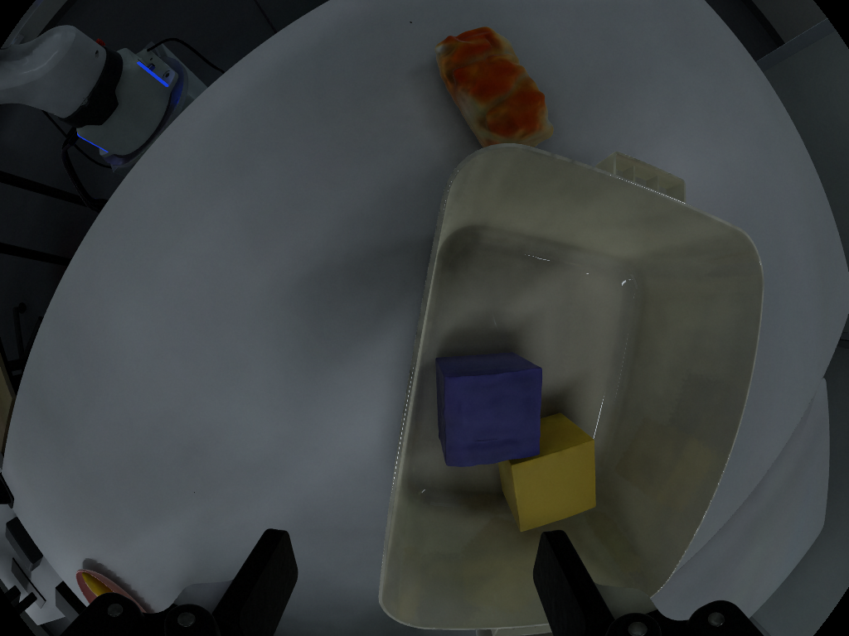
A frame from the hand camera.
Checking alignment with the spot at pixel <251, 130>: does the arm go left or right?
1: right 2: left
=> 2
Checking alignment with the yellow block: does the arm go left or right?
1: left 2: right
=> 2
Checking alignment with the purple cube: does the arm go left or right?
1: left 2: right
=> 2
Checking alignment with the spot at pixel <614, 62>: does the arm go left or right?
1: left 2: right
=> 2
Checking alignment with the spot at pixel <472, 125>: does the arm go left or right?
1: left 2: right
=> 2
